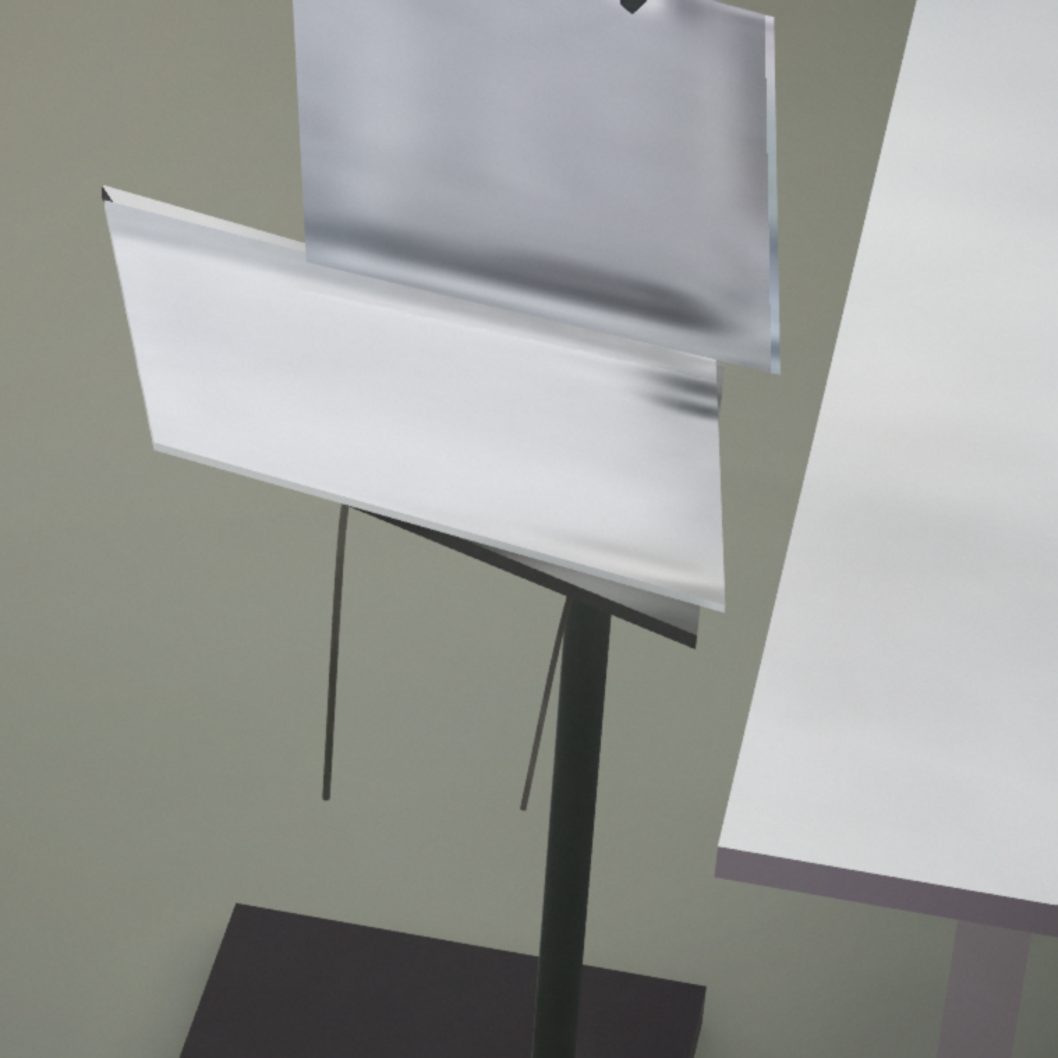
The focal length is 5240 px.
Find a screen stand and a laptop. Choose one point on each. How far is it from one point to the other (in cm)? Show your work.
Screen stand: pixel (583, 1015), depth ~ 418.7 cm
Laptop: pixel (485, 382), depth ~ 348.1 cm
Gap in the image plane ~ 49.5 cm
Depth gap = 418.7 - 348.1 = 70.6 cm
Total distance = sqrt(gap in the image plane**2 + depth gap**2) = sqrt(49.5**2 + 70.6**2) = 86.2 cm
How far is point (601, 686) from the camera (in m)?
3.772
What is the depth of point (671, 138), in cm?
345.3
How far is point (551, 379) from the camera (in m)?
3.487
